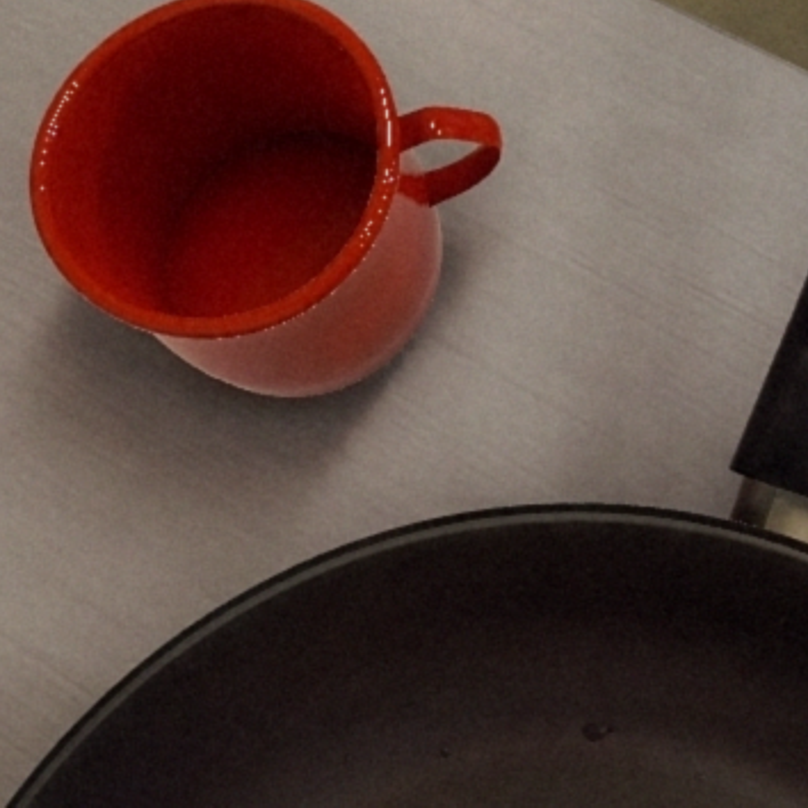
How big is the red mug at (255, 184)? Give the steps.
Actual size: about 10.9 cm
Opposite edges: (71, 74), (435, 292)
Size in pixels = sqrt((435 - 71)^2 + (292 - 74)^2) = 424 px
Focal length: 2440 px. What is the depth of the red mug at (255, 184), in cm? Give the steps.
Distance = focal length * actual size / size in pixels = 2440 * 10.9 / 424 = 62.7 cm
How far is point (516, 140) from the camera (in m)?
0.662
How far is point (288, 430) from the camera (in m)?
0.645
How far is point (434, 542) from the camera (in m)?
0.567
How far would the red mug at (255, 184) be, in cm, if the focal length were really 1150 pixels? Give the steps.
Distance = focal length * actual size / size in pixels = 1150 * 10.9 / 424 = 29.6 cm
